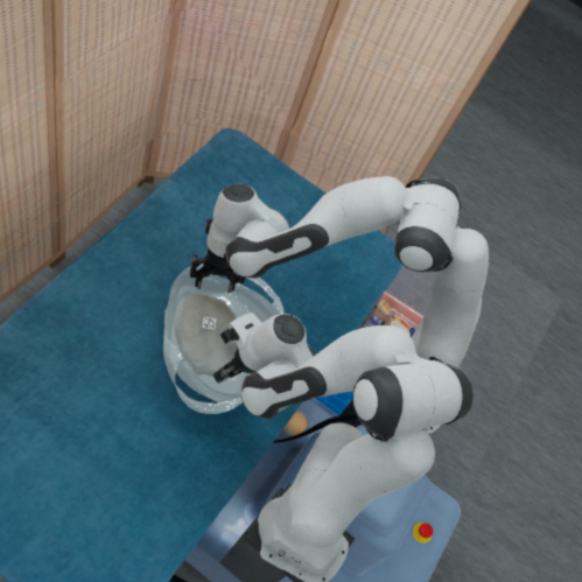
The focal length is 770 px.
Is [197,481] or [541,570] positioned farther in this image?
[541,570]

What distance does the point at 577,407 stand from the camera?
3.06m

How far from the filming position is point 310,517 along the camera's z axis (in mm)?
1413

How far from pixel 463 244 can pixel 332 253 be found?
2.426 feet

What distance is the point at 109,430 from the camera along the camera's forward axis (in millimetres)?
1801

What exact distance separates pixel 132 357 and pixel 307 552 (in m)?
0.64

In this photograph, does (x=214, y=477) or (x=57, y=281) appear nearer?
(x=214, y=477)

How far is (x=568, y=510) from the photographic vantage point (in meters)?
2.80

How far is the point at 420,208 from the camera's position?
1518 mm

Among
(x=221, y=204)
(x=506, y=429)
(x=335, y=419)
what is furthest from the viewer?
(x=506, y=429)

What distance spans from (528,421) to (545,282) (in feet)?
2.32

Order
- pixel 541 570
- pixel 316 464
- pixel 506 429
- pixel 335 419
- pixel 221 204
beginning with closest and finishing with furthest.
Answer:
pixel 316 464
pixel 221 204
pixel 335 419
pixel 541 570
pixel 506 429

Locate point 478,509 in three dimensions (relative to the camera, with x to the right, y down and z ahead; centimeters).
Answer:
(67.4, 78.2, 271.2)

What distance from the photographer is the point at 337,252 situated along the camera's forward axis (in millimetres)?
2253

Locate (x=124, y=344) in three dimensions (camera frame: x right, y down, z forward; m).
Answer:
(-0.418, 0.135, 1.926)

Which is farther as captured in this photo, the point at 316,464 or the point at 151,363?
the point at 151,363

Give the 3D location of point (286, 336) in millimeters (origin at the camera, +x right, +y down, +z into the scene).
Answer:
(-9, 93, 1556)

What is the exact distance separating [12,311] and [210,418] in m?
1.11

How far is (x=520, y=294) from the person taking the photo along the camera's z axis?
3.29m

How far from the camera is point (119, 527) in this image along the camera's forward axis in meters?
1.69

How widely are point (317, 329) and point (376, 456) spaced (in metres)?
0.83

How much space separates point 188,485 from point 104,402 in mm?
283

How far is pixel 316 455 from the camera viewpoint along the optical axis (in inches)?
59.04
